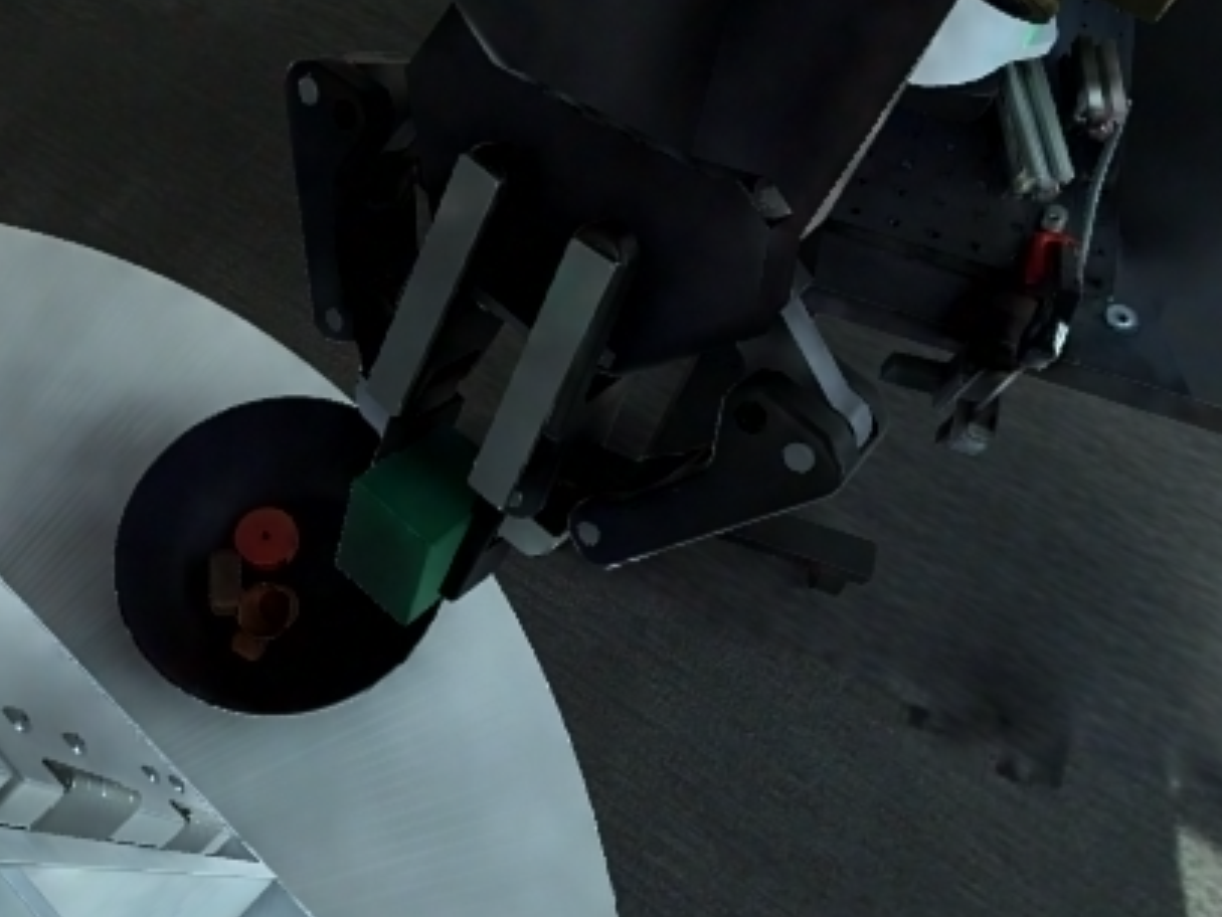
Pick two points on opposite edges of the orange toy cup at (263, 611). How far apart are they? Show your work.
True span ≈ 4.3 cm
Edge pixels: (231, 645), (287, 588)
Span in the image = √((287 − 231)² + (645 − 588)²) = 80 px
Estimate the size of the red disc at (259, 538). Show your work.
True span ≈ 3.5 cm
Edge pixels: (235, 538), (298, 538)
Span in the image = 298 − 235 = 63 px
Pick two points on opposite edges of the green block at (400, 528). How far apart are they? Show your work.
True span ≈ 4.5 cm
Edge pixels: (372, 597), (445, 422)
Span in the image = √((445 − 372)² + (597 − 422)²) = 190 px
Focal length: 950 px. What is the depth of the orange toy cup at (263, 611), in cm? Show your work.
Depth = focal length × true span ÷ span in the image = 950 × 4.3 ÷ 80 = 51.1 cm
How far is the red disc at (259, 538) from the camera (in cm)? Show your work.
Depth = focal length × true span ÷ span in the image = 950 × 3.5 ÷ 63 = 52.8 cm
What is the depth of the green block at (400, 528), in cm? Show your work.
Depth = focal length × true span ÷ span in the image = 950 × 4.5 ÷ 190 = 22.5 cm
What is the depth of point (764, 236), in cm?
14.8
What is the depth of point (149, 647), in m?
0.47
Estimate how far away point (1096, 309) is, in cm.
59.1
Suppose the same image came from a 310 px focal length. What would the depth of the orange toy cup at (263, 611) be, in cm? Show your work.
Depth = focal length × true span ÷ span in the image = 310 × 4.3 ÷ 80 = 16.7 cm
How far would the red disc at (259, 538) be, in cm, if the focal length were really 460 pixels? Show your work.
Depth = focal length × true span ÷ span in the image = 460 × 3.5 ÷ 63 = 25.6 cm
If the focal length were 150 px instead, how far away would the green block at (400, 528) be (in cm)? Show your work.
Depth = focal length × true span ÷ span in the image = 150 × 4.5 ÷ 190 = 3.6 cm
